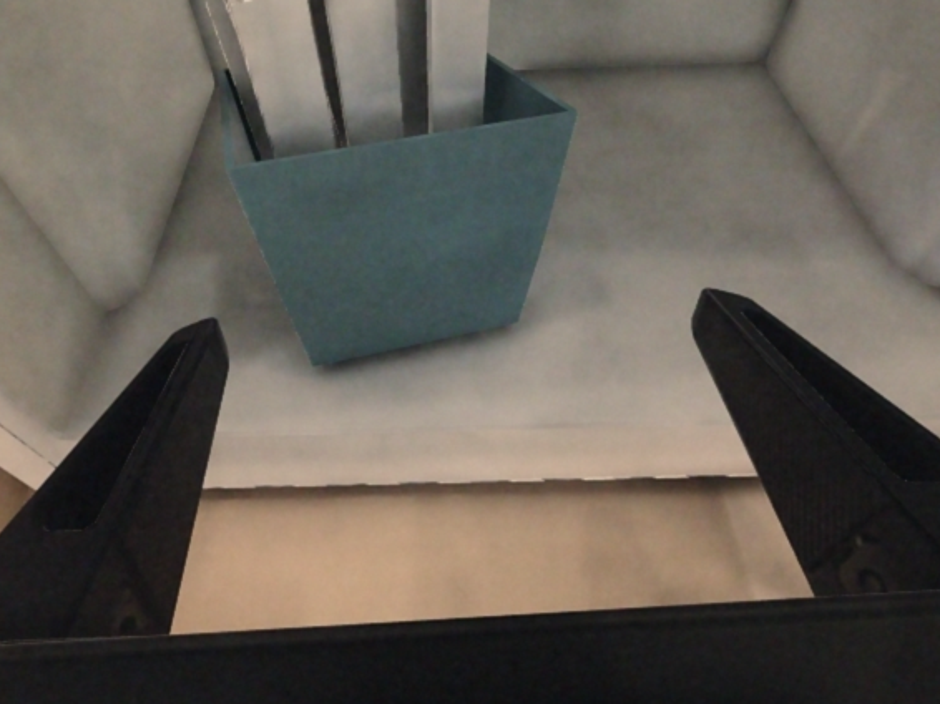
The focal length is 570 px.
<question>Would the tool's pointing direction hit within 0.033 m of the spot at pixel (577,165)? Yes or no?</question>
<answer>No.</answer>
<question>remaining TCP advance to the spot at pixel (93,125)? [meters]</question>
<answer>0.106 m.</answer>
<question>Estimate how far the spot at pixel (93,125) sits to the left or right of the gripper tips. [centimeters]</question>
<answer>Left: 11.2 cm.</answer>
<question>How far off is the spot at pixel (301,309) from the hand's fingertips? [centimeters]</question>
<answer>6.2 cm.</answer>
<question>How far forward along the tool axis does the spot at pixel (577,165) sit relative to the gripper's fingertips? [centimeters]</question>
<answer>15.2 cm.</answer>
